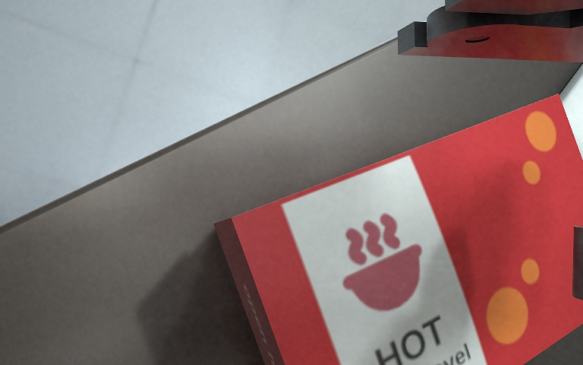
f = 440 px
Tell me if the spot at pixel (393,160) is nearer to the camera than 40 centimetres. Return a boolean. true
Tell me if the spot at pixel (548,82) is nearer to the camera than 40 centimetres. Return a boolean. true
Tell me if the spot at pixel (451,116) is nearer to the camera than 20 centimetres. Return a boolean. false
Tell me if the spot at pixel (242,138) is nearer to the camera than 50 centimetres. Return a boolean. true
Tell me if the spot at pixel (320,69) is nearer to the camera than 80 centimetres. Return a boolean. false
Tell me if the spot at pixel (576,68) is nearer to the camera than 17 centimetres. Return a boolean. false
